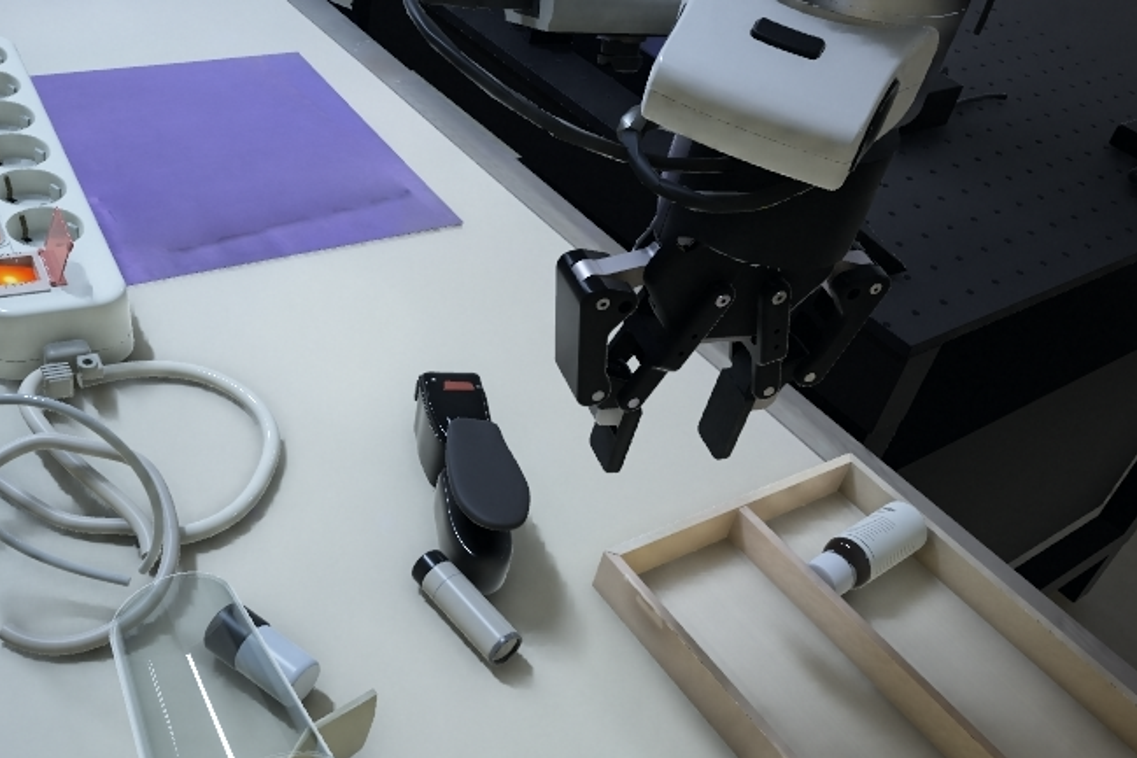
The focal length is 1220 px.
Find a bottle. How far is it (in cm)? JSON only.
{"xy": [887, 534], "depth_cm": 61.2}
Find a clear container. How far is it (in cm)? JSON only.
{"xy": [200, 666], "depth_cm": 43.8}
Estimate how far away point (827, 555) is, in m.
0.600
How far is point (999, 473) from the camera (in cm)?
123.9
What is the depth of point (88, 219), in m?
0.675
